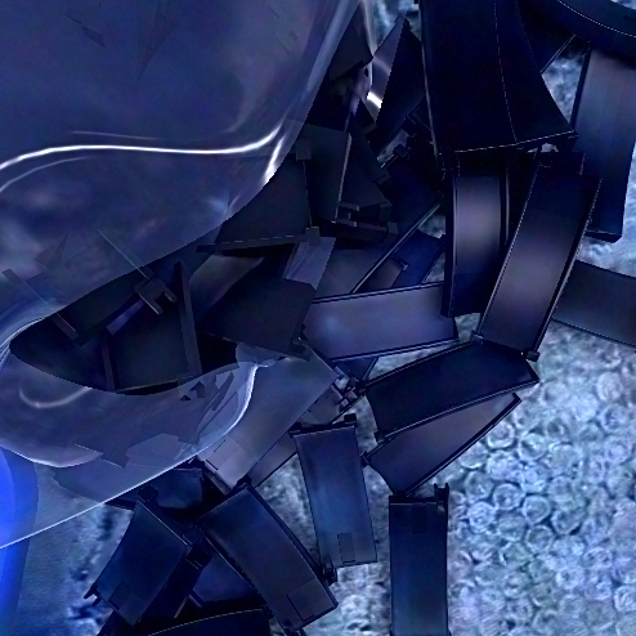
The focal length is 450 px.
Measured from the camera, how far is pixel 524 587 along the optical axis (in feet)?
0.438

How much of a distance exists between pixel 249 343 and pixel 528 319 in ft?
0.269

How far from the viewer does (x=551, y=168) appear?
0.135 metres

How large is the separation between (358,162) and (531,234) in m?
0.053

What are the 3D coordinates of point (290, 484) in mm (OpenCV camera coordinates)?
(-8, 60, 147)

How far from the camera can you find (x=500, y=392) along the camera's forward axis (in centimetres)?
12.8

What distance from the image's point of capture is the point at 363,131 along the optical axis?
0.449ft

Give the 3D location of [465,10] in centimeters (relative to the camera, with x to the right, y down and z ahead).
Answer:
(4.1, -7.6, 13.7)

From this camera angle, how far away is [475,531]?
0.138 meters

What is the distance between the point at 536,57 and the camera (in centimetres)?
14.8

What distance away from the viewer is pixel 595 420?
0.452ft

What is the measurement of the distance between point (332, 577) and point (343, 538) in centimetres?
1.7

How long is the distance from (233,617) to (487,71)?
0.176 m

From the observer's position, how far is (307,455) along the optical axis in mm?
137

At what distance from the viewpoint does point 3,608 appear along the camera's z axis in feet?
0.401

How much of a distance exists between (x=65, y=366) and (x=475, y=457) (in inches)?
4.73

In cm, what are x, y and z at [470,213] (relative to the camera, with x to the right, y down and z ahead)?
(4.5, -2.6, 13.5)
